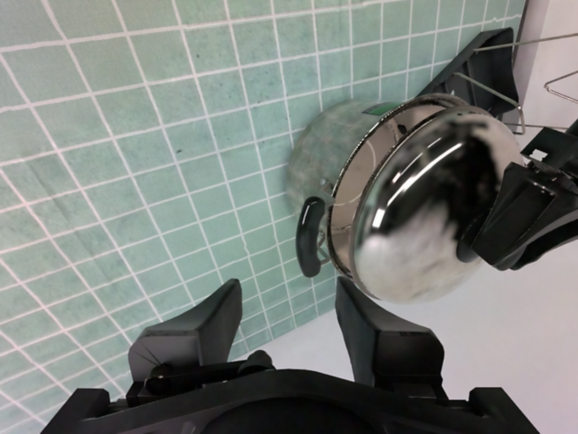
The distance from the camera to the black rack at (464, 74) comes out to 42.2 centimeters.
The distance from the camera to the spot at (400, 79) comes out to 37.9 centimeters.
The distance from the camera to the spot at (351, 317) comes out to 12.9 centimeters.
